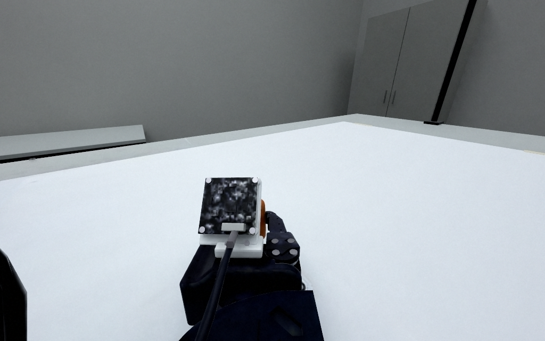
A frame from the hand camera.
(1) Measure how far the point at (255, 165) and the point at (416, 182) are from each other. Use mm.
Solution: Approx. 329 mm
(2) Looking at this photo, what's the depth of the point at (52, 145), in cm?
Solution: Approx. 120.6 cm
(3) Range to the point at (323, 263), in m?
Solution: Approx. 0.209 m
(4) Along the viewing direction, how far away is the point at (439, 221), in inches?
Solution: Approx. 10.8 in
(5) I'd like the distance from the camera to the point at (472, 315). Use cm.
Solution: Approx. 16.2 cm
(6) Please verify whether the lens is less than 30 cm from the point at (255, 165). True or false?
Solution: False
